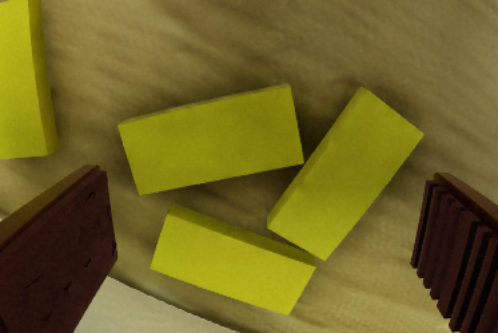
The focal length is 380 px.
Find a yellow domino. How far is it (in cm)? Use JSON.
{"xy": [251, 256], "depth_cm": 10.7}
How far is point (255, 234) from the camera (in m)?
0.112
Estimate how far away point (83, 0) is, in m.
0.089
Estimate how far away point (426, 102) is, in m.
0.099
